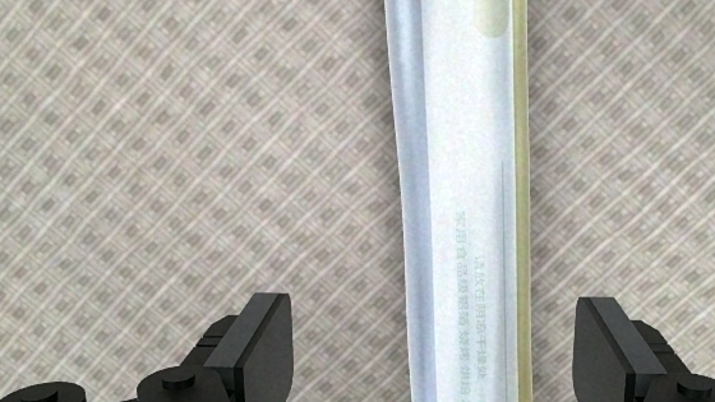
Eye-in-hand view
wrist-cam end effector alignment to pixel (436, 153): 0.1 centimeters right and 3.3 centimeters up
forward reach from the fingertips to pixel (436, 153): 4.1 centimeters
